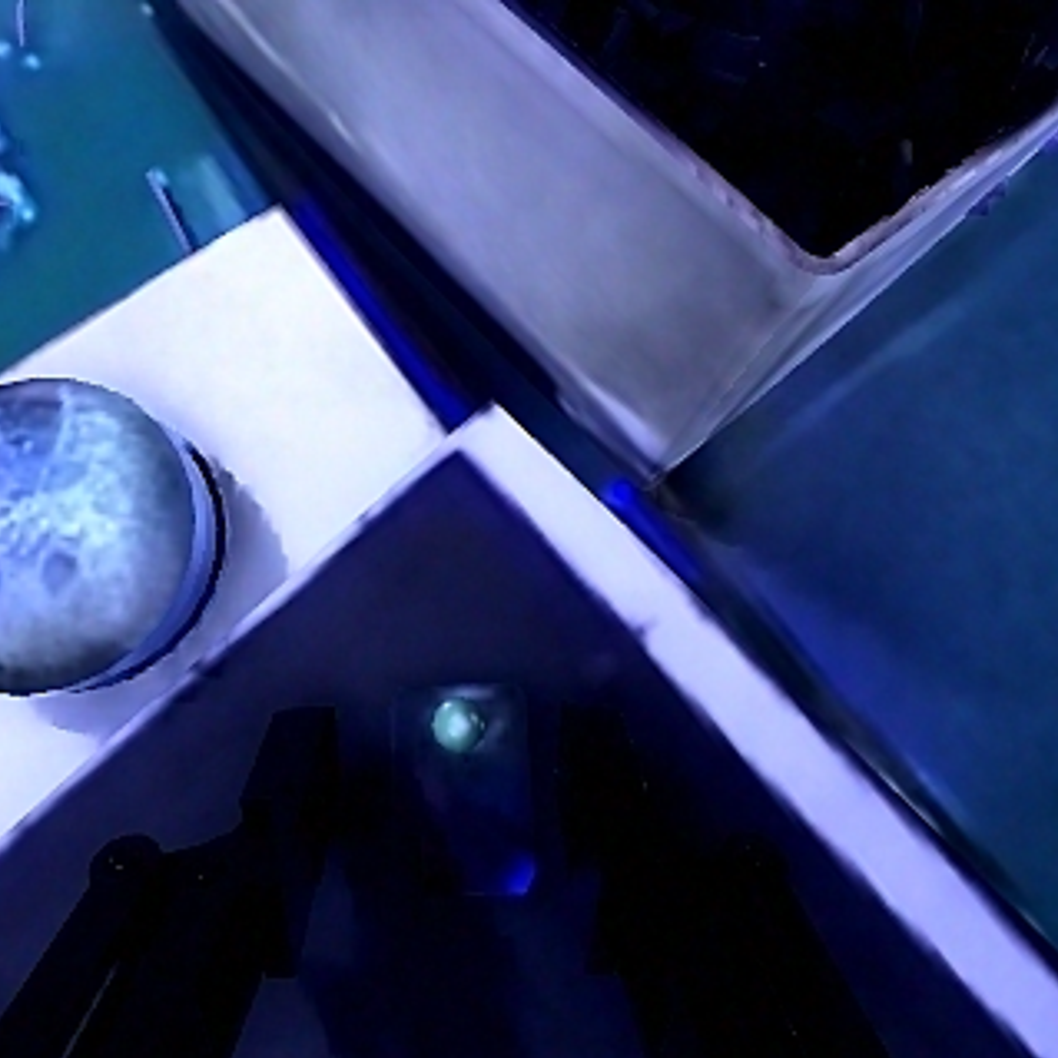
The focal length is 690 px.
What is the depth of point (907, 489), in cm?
13.5
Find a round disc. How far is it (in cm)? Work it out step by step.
Location: (101, 505)
Endpoints: (51, 378), (51, 695)
Apparent size = 695 − 378 = 317 px
Real size ≈ 5.2 cm
Depth = focal length × real size / apparent size = 690 × 5.2 / 317 = 11.3 cm
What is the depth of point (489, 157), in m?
0.093
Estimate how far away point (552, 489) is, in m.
0.123
